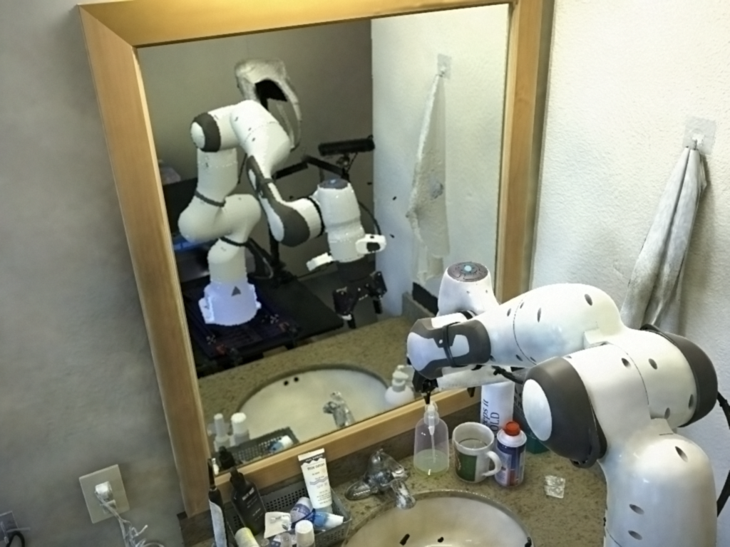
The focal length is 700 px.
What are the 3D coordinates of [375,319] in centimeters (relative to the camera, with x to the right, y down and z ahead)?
(2.2, 9.7, 146.8)

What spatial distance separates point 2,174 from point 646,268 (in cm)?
105.2

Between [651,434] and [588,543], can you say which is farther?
[588,543]

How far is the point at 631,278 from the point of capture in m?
1.240

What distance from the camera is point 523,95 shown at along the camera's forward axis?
1.405 metres

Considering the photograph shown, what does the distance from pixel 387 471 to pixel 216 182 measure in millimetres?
752

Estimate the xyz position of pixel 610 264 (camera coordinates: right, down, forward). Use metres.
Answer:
(0.495, -0.018, 1.404)

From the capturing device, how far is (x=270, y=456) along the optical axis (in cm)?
147.4

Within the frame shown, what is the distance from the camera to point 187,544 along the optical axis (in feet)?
4.733

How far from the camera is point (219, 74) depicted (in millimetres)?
1113

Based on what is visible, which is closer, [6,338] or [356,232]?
[6,338]

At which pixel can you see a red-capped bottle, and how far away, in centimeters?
[510, 472], 154.1 centimeters

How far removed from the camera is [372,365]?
151.6 cm

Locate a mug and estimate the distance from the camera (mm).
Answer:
[465, 468], 1558 mm

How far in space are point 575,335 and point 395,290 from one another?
682 mm

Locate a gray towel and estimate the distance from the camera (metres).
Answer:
(684, 198), 1.161 metres

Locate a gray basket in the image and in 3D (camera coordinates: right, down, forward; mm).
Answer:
(345,527), at (-40, 520, 1426)

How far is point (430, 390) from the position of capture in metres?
1.360

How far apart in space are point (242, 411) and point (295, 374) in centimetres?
12.8

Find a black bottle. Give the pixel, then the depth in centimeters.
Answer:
[243,505], 141.6 centimeters

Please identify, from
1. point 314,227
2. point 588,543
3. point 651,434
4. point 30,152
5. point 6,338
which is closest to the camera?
point 651,434

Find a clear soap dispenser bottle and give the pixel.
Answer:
(433, 444)

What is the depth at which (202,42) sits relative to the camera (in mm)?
1082
